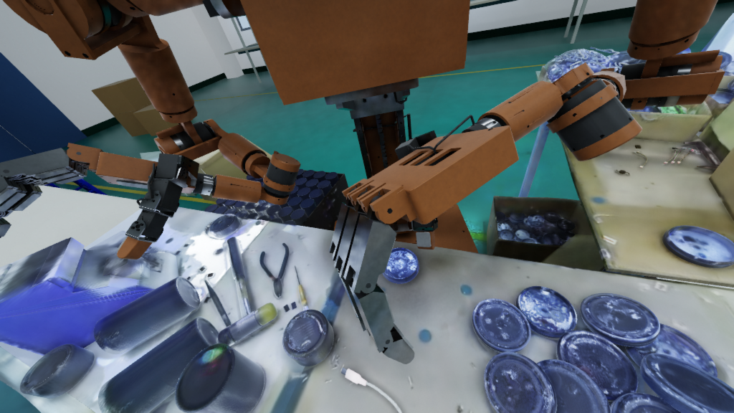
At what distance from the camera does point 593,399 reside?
226mm

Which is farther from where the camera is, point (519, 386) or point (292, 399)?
point (292, 399)

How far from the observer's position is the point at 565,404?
23.2 centimetres

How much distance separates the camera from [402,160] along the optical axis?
0.308 meters

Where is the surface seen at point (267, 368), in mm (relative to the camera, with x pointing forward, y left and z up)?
(330, 139, -224)

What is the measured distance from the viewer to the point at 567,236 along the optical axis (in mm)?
1047

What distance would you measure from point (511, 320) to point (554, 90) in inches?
11.17

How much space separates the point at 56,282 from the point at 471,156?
0.586m

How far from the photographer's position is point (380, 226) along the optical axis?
0.202m

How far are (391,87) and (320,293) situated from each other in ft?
1.176

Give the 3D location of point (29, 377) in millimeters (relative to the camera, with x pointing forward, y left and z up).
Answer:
(348, 493, -249)

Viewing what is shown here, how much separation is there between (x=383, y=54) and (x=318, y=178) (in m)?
0.853

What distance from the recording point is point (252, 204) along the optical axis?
1.093 meters

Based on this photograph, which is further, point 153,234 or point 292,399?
point 153,234

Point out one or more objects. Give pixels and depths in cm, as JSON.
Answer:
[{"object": "short dark cylinder", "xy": [298, 339], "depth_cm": 31.9}]

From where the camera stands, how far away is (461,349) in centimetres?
30.4

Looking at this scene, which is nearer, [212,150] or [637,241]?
[637,241]

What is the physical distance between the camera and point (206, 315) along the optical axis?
410mm
